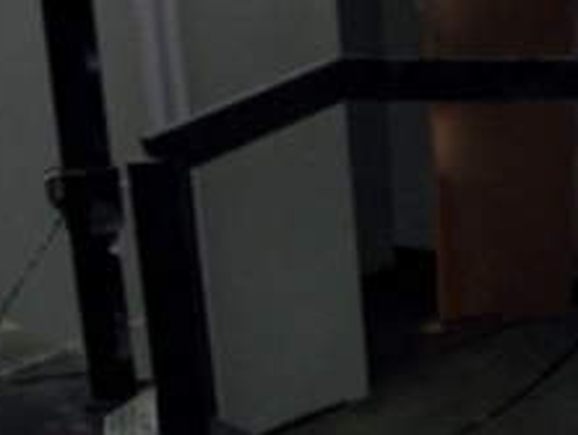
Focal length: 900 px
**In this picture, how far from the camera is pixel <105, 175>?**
Along the camera's viewing axis, pixel <105, 175> is 63.9 cm out.

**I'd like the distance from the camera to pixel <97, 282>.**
The depth of pixel <97, 282> is 65.8 cm.

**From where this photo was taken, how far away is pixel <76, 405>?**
The camera sees pixel <76, 405> at a depth of 67.4 cm.

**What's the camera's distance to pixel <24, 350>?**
Measured from the camera, pixel <24, 350> is 81.5 cm away.

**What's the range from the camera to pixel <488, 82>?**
Seen from the camera, pixel <488, 82> lies at a depth of 52.1 cm.

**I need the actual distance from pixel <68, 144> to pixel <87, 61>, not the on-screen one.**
Straight-line distance, pixel <68, 144> to pixel <87, 61>: 5.9 cm.

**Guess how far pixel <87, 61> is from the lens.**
From the viewpoint of this photo, pixel <87, 61> is 63.0 cm away.

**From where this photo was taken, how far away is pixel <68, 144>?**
The estimated depth of pixel <68, 144> from the camera is 63.8 cm.

